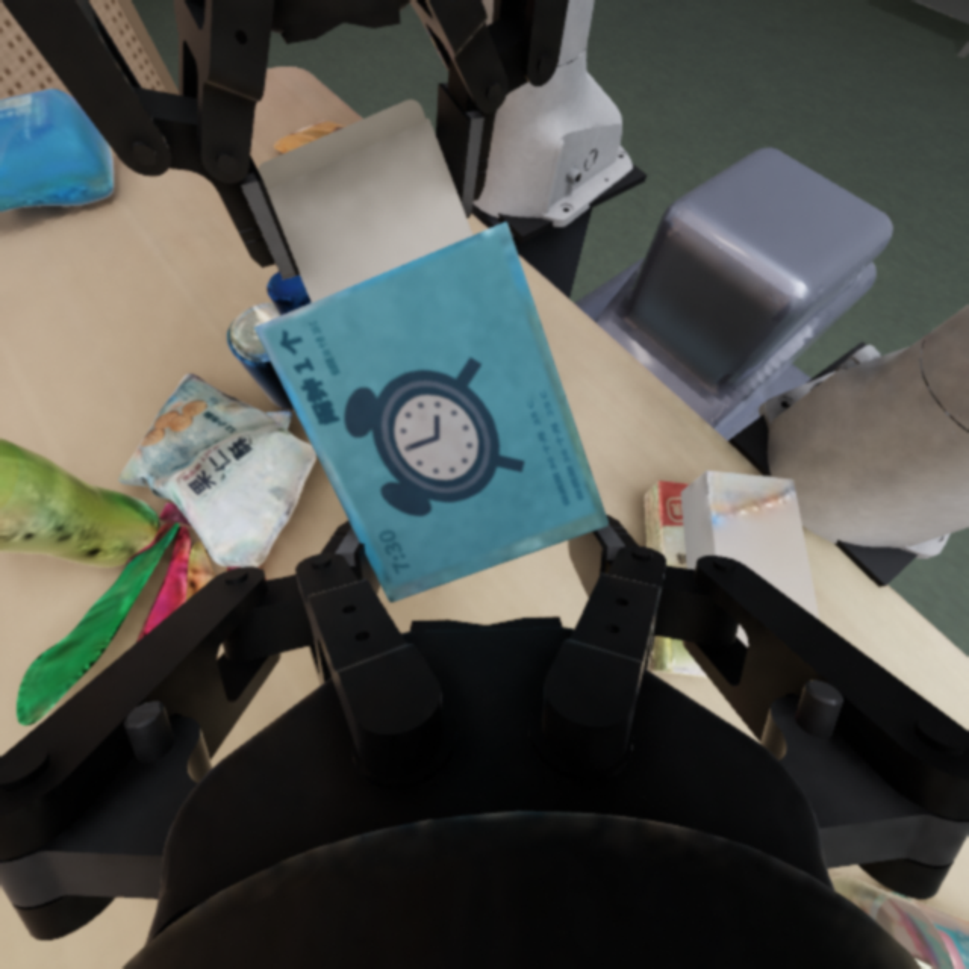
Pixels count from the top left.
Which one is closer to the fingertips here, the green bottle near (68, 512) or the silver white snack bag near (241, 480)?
The silver white snack bag.

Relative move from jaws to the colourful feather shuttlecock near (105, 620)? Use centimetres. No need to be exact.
27 cm to the left, 13 cm down and 13 cm forward.

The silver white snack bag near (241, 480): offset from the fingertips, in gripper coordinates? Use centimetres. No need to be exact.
18 cm to the left, 4 cm down and 18 cm forward.

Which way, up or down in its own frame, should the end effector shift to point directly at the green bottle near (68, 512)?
Down.

